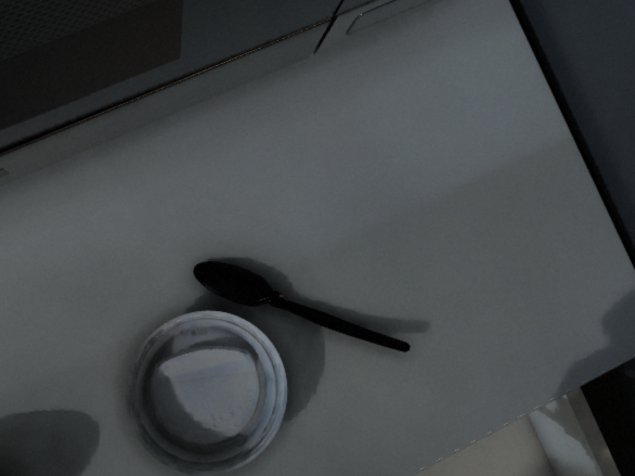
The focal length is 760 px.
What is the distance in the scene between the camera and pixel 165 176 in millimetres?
461

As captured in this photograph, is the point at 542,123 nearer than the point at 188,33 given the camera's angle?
No

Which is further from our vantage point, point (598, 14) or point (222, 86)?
point (598, 14)

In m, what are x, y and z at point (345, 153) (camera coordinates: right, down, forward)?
(0.017, -0.053, 0.484)

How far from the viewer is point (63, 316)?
1.449 ft

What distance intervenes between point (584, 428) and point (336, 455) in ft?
0.689

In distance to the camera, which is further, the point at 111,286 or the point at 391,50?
the point at 391,50

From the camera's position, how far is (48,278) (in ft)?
1.450

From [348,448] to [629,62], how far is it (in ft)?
0.924

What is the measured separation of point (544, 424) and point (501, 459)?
0.048 meters

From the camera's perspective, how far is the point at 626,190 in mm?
503

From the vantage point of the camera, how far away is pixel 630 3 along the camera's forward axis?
430 millimetres

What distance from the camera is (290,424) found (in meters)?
0.462

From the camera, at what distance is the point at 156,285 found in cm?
45.4

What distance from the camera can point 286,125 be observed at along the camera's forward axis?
478 millimetres

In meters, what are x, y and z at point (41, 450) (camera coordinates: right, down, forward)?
(-0.159, 0.122, 0.433)

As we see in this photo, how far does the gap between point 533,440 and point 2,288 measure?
0.444m
